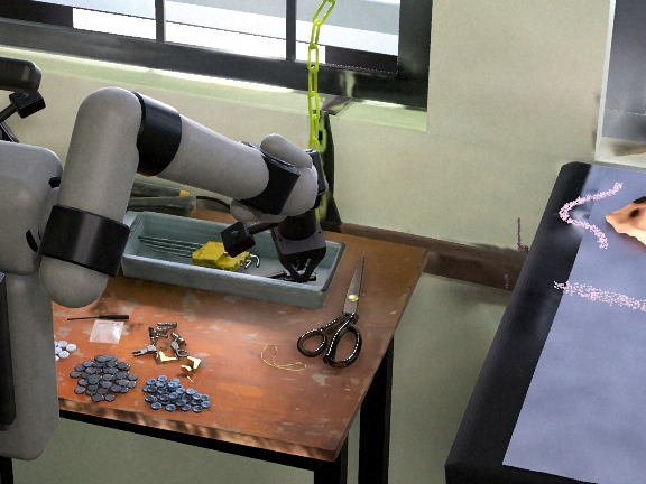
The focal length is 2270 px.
nearer the camera? the spot at (28,382) or the small clear zip bag at (105,332)
Use a full sentence.
The spot at (28,382) and the small clear zip bag at (105,332) differ in depth, and the closer of them is the spot at (28,382).
I need to know if the black handled scissors at (345,325) is closer than 5.4 m to the camera. Return a boolean.
True
Is the spot at (88,146) more distant from the camera than 5 m? Return a boolean.
False
Estimate the camera's range to the spot at (305,175). Use meters. Use a full sentence.
From the viewpoint of this photo, the spot at (305,175) is 2.9 m away.
Where along the depth axis is the spot at (141,428), counting from the camera? Use meters. Use a full sentence.
The camera depth at the spot at (141,428) is 3.2 m.
For the spot at (359,453) and the spot at (598,260), which is farther from the camera? Use a full sentence.
Comparing how far the spot at (359,453) and the spot at (598,260) are from the camera, the farther is the spot at (359,453).
Estimate the camera's range to the spot at (107,383). Use meters. Use a full sentence.
The spot at (107,383) has a depth from the camera of 3.1 m.
